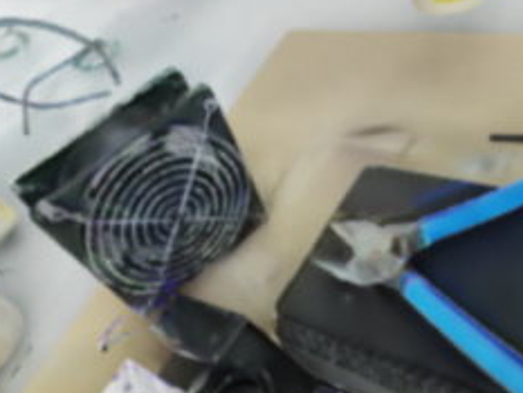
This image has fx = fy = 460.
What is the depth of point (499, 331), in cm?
17.8
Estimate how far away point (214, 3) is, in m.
0.599
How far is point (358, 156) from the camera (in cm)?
36.9
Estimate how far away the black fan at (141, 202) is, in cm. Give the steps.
Real size ~ 12.2 cm
Edge pixels: (69, 254), (233, 138)
Apparent size = sqrt((233 - 69)**2 + (254 - 138)**2) = 201 px
Depth = focal length * real size / apparent size = 460 * 12.2 / 201 = 27.9 cm
